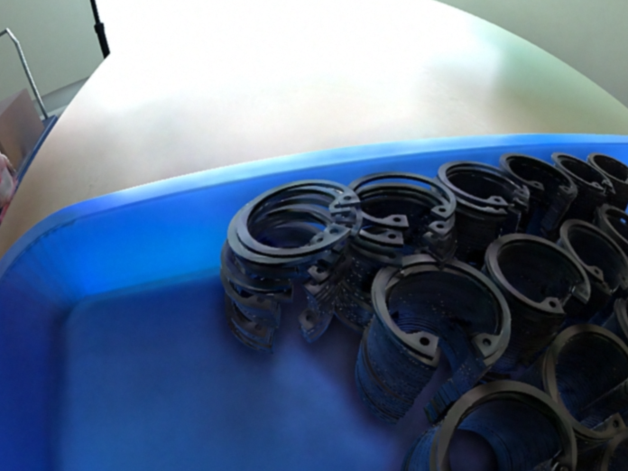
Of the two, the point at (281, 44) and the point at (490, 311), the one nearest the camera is the point at (490, 311).
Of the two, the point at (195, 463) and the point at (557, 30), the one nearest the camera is the point at (195, 463).
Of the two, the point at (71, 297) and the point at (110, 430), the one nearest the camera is the point at (110, 430).
